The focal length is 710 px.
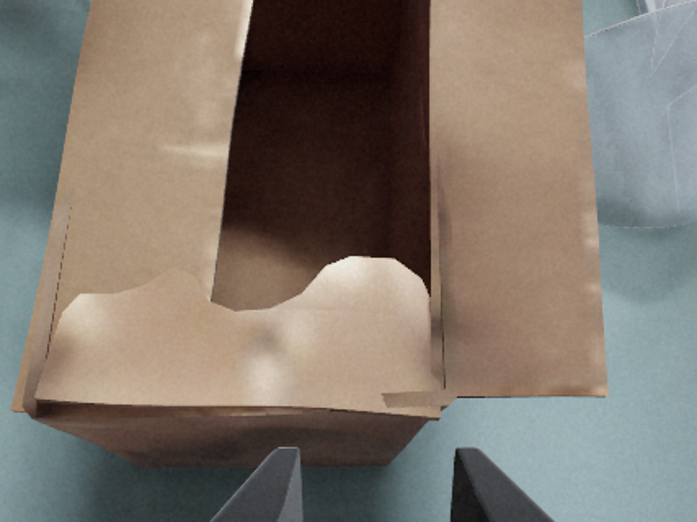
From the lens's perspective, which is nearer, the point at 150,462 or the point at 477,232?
the point at 477,232

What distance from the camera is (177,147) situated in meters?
0.22

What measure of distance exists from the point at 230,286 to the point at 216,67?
138 millimetres

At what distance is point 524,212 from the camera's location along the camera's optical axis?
213 mm

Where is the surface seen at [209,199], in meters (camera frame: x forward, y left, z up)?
(0.218, 0.042, 0.019)

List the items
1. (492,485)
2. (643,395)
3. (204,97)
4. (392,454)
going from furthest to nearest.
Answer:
(643,395) > (392,454) > (204,97) > (492,485)

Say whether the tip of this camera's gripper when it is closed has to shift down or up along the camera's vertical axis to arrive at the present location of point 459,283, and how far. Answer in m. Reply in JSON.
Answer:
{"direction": "up", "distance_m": 0.023}

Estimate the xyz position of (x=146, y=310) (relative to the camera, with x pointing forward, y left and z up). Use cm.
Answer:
(20.1, 5.7, -1.4)

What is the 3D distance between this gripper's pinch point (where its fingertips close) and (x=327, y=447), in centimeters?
18.3

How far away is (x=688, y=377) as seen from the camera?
13.57 inches

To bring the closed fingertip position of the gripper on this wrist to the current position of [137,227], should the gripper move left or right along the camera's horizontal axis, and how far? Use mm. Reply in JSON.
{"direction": "left", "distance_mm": 66}

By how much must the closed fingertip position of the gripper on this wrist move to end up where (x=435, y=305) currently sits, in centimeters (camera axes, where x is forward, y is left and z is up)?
(11.3, -2.1, 1.6)

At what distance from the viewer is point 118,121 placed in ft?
0.73

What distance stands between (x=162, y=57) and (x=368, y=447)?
0.16m

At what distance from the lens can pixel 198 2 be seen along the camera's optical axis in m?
0.24

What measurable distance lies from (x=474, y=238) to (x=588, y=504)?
0.18 metres

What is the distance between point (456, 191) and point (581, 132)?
0.04 metres

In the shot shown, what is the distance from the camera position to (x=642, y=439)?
0.33m

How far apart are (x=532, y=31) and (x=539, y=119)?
1.34 inches

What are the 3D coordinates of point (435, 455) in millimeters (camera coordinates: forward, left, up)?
(328, -40, -90)

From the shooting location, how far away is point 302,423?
0.739 feet

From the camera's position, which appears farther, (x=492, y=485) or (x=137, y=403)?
(x=137, y=403)

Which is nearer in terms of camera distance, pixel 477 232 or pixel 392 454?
pixel 477 232

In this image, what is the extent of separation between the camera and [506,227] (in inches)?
8.33

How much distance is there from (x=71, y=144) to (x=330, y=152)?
0.575 feet

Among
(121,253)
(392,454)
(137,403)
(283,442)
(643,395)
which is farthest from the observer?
(643,395)

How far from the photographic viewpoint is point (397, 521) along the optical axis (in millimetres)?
317
